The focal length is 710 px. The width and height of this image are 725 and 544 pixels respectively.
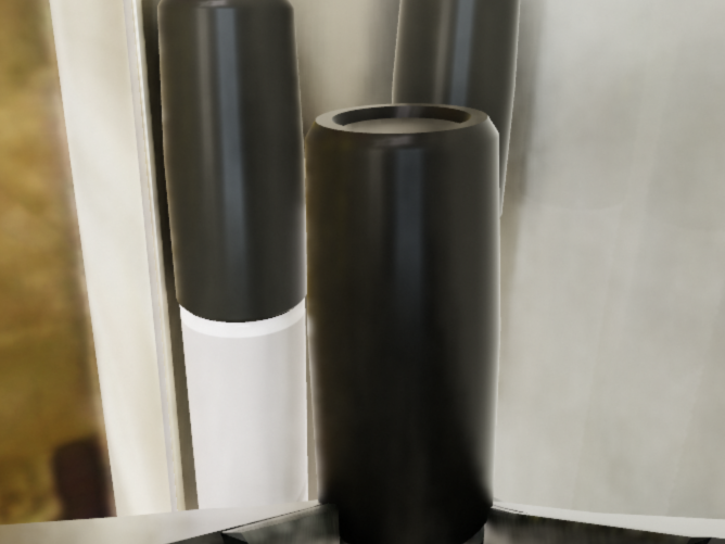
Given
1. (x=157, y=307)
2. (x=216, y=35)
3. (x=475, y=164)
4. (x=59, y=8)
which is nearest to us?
(x=475, y=164)

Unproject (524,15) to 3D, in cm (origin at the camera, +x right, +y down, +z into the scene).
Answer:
(2.5, -3.9, 10.9)

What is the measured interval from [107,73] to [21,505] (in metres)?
0.685

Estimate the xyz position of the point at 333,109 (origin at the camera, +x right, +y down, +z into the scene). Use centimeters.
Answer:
(-0.4, -2.4, 10.7)

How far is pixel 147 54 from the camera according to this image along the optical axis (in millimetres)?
92

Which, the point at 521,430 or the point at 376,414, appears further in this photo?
the point at 521,430

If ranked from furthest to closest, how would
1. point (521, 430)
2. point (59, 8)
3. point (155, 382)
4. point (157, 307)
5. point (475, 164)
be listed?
point (59, 8)
point (155, 382)
point (521, 430)
point (157, 307)
point (475, 164)

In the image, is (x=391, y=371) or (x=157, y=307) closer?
(x=391, y=371)

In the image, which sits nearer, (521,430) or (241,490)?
(241,490)

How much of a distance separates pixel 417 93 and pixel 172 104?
0.110ft

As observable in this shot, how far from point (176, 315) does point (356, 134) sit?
6.2 centimetres

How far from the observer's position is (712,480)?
91mm

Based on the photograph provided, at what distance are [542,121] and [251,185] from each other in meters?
0.048

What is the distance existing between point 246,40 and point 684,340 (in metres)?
0.066

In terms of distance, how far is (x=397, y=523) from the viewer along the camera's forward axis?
0.064 metres

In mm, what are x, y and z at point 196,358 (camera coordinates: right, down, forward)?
(-22, 12, 96)

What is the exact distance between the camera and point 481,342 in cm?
6.0

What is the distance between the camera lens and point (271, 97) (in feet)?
0.275

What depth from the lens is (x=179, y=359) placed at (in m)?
0.109

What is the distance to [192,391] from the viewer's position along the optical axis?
0.100m

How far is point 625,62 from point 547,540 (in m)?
0.068

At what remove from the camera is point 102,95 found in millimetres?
574

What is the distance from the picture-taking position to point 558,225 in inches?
4.29
